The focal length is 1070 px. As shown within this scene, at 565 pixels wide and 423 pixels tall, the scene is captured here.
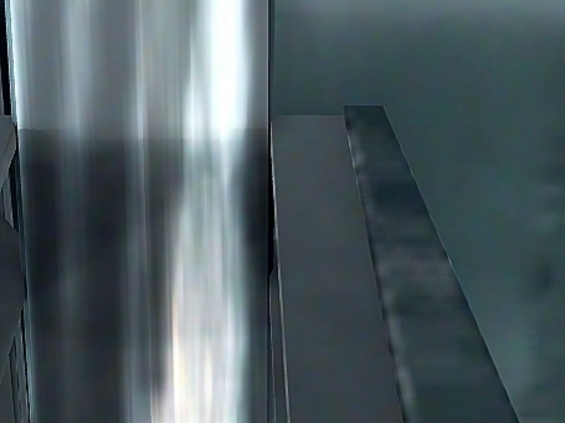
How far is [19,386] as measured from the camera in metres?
0.156

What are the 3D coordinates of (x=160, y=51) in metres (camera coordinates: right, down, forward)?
(-0.012, -0.016, 0.106)

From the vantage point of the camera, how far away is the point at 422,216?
3.67 inches

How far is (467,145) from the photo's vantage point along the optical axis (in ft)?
0.500

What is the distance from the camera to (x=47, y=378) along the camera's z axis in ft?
0.386

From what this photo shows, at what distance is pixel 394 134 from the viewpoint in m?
0.106

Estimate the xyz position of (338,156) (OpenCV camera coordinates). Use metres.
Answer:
(0.005, -0.005, 0.103)

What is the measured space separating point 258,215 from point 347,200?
1.7cm

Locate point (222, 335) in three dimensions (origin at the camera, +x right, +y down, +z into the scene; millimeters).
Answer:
(-6, 13, 117)

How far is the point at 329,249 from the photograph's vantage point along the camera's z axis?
0.295ft

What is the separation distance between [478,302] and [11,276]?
0.075 m

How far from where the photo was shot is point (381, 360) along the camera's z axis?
0.078m

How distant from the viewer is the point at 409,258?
0.288ft

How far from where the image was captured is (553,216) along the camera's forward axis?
0.157 meters
